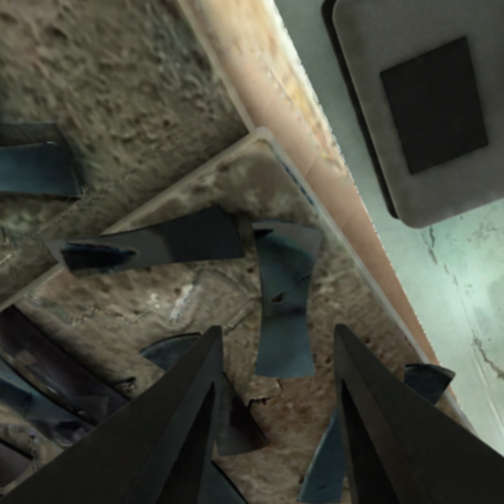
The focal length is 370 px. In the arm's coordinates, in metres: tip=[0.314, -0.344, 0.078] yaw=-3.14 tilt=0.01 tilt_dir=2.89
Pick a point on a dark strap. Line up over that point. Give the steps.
Dark strap: at (286, 284)
Where the gripper would land: (278, 321)
Error right in the picture ≈ 0.002 m
Error up in the picture ≈ 0.014 m
Picture right, in the arm's axes = (cos(yaw), sin(yaw)) = (cos(-3.14), sin(-3.14)) = (-1.000, -0.002)
Picture up, in the arm's axes = (-sin(yaw), cos(yaw)) = (0.002, -1.000)
Move = error right * picture right + error up * picture up = 0.002 * (-1.000, -0.002) + 0.014 * (0.002, -1.000) = (-0.002, -0.014) m
New position = tip + move = (0.314, -0.344) + (-0.002, -0.014) = (0.312, -0.358) m
Distance to move = sqrt((-0.002)^2 + (-0.014)^2) = 0.014 m
Lined up already (within 0.02 m)? 0.014 < 0.02, so yes
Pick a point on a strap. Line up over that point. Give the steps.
Strap: at (17, 175)
Where the gripper would land: (278, 321)
Error right in the picture ≈ -0.079 m
Error up in the picture ≈ 0.045 m
Picture right, in the arm's axes = (cos(yaw), sin(yaw)) = (cos(-3.14), sin(-3.14)) = (-1.000, -0.002)
Picture up, in the arm's axes = (-sin(yaw), cos(yaw)) = (0.002, -1.000)
Move = error right * picture right + error up * picture up = -0.079 * (-1.000, -0.002) + 0.045 * (0.002, -1.000) = (0.079, -0.045) m
New position = tip + move = (0.314, -0.344) + (0.079, -0.045) = (0.393, -0.389) m
Distance to move = sqrt(0.079^2 + (-0.045)^2) = 0.091 m
Lined up already (within 0.02 m)? 0.091 >= 0.02, so no
